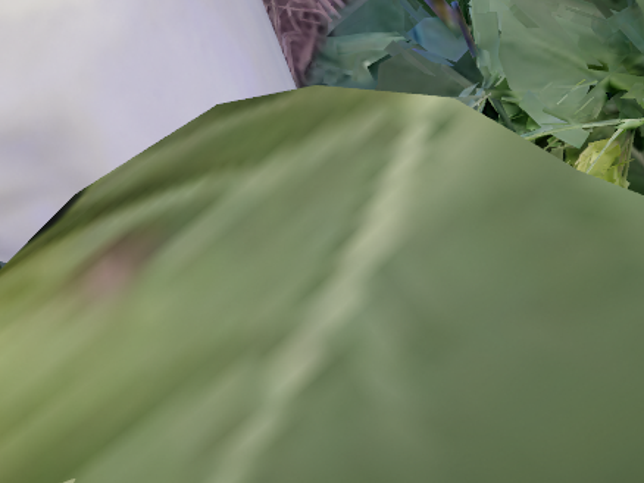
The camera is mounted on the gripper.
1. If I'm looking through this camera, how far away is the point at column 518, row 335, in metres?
The depth is 0.067 metres.
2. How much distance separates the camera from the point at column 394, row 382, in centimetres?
It's 7.2 centimetres away.
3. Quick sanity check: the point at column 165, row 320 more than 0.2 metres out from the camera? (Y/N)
N
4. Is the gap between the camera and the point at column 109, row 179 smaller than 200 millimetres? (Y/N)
Y
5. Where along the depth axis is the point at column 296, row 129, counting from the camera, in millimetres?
116 millimetres or so.
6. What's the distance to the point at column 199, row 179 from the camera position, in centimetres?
Estimated at 11.8 centimetres.
